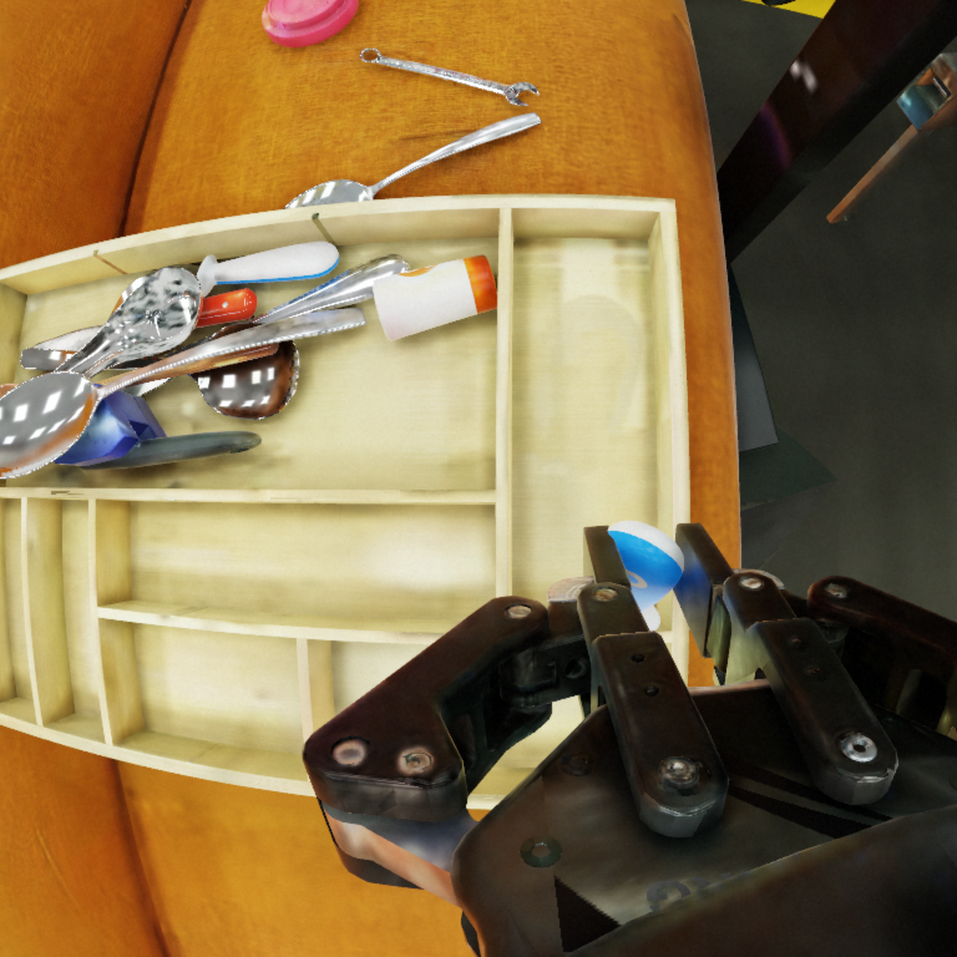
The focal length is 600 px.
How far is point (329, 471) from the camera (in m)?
0.302
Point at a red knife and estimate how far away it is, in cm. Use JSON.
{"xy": [239, 300], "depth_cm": 29.3}
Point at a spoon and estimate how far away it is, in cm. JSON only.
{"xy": [166, 320], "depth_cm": 29.1}
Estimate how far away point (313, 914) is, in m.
0.396
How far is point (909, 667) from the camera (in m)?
0.101
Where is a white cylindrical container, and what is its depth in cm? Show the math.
Location: (450, 300)
Endpoints: (377, 312), (493, 276)
Span in pixels = sqrt((493 - 377)^2 + (312 - 276)^2) = 121 px
Physical span ≈ 5.9 cm
Depth = focal length * physical span / span in pixels = 600 * 5.9 / 121 = 29.3 cm
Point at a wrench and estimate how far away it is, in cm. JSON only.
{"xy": [467, 80], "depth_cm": 43.3}
